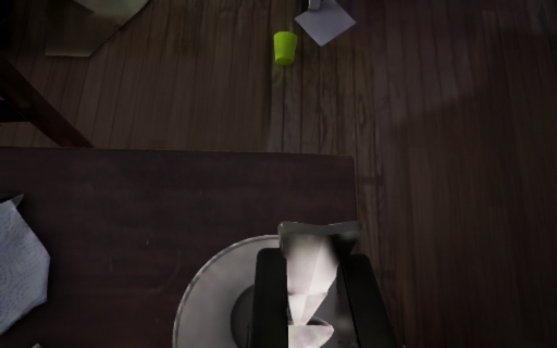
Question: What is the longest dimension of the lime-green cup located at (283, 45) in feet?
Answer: 0.3 feet

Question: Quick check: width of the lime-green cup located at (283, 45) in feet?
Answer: 0.2 feet

